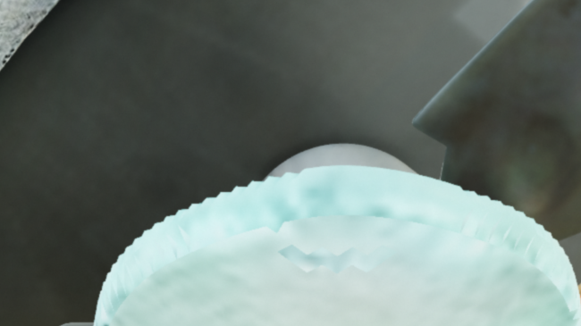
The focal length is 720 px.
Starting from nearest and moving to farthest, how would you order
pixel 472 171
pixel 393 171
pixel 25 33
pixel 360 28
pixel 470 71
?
pixel 393 171 < pixel 470 71 < pixel 472 171 < pixel 25 33 < pixel 360 28

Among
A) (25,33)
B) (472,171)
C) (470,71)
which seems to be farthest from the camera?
(25,33)

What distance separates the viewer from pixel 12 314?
445mm

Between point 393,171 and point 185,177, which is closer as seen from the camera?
point 393,171

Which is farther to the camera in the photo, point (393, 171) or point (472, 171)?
point (472, 171)

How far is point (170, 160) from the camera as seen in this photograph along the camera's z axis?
0.431 metres

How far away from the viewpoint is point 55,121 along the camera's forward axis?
42.5 cm

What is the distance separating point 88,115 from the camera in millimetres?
425

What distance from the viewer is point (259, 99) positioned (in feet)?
1.397

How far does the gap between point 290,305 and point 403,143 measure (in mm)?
373

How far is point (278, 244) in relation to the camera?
0.210 ft

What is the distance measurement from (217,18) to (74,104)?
9.8 centimetres

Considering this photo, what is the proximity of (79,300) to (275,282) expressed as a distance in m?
0.405

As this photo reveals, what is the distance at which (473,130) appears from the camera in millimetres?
240

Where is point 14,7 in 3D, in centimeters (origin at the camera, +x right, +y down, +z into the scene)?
(-14.8, -8.4, 38.8)

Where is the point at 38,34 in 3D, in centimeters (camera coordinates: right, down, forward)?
(-14.5, -7.4, 41.6)

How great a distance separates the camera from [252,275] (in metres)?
0.066

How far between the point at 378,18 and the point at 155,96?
0.456 feet

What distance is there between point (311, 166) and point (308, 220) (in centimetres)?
29.9

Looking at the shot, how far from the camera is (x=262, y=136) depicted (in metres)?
0.430

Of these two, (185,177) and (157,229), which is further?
(185,177)

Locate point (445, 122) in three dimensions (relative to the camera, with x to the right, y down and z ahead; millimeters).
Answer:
(53, -14, 242)

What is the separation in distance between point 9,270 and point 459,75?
0.320 m
